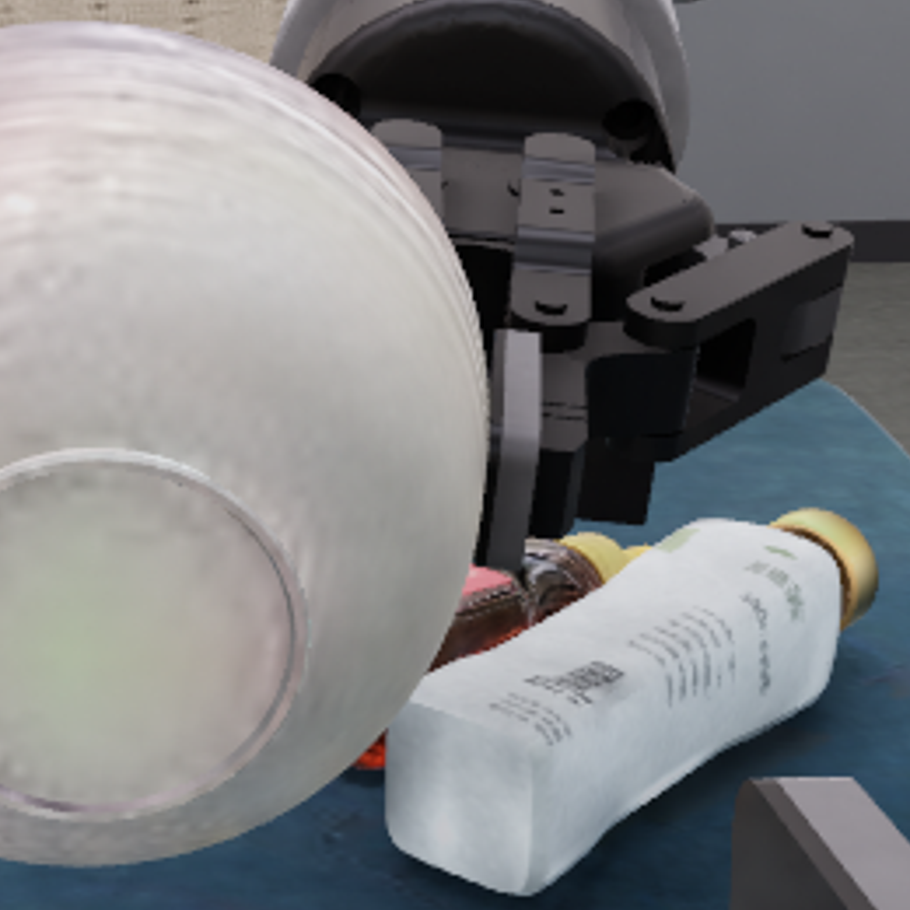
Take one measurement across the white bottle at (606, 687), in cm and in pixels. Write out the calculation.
Actual size ≈ 6.1 cm
Edge pixels: (556, 614), (673, 783)
Size in the image = sqrt((673 - 556)^2 + (783 - 614)^2) = 206 px
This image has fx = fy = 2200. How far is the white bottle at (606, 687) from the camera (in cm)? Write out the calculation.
Distance = focal length * actual size / size in the image = 2200 * 6.1 / 206 = 65.1 cm
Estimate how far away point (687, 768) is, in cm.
67.0
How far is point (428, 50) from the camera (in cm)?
39.9
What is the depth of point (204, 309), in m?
0.26
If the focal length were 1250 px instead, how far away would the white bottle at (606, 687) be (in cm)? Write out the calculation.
Distance = focal length * actual size / size in the image = 1250 * 6.1 / 206 = 37.0 cm
